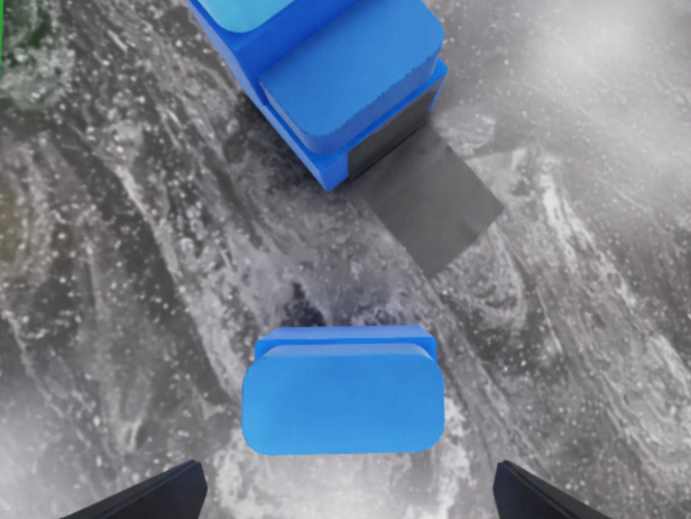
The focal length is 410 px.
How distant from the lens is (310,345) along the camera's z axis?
14.5 centimetres

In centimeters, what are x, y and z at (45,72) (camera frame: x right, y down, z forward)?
(-13.8, -8.8, 19.5)

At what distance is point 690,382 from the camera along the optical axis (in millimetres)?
177

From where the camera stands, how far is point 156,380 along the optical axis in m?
0.19

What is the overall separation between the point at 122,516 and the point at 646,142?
0.23m

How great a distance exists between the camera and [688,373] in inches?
6.98

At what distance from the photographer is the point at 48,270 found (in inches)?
7.53

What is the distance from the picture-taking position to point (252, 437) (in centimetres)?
12.7

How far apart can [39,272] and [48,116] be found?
0.07m

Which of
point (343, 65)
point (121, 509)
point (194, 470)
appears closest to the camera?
point (121, 509)

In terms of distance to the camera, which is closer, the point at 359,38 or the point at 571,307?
the point at 359,38

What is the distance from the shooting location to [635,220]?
181 mm

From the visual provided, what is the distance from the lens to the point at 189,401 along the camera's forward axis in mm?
186

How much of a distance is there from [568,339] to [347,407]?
0.369ft

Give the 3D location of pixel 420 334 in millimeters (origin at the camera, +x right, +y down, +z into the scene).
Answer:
(29, 27, 154)

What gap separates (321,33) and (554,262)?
13.7 centimetres

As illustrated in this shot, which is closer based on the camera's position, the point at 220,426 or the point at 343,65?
the point at 343,65
